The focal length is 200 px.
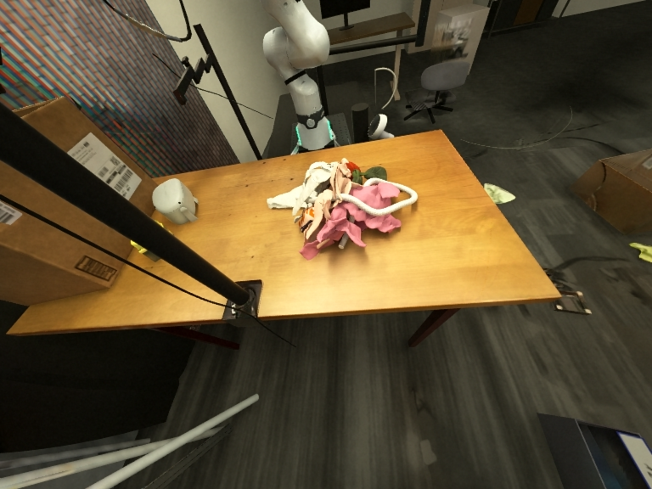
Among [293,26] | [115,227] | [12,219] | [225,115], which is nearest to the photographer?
[115,227]

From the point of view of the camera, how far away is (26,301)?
0.518 meters

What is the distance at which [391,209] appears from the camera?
433 millimetres

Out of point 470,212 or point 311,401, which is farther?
point 311,401

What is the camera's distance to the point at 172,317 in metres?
0.440

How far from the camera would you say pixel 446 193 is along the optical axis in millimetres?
514

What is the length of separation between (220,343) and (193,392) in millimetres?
371

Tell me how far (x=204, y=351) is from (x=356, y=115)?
5.101 feet

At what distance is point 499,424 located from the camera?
867 mm

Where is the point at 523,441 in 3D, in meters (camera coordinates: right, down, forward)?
(0.815, 0.812, 0.828)

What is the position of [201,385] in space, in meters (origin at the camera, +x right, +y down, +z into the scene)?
(-0.713, 0.810, 1.149)

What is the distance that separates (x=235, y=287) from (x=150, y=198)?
1.864 feet

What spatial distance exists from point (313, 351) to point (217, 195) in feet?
3.145

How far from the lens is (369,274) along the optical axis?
420 mm

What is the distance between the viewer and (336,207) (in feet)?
1.373

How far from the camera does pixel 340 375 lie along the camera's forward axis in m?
1.064

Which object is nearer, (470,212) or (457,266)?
(457,266)
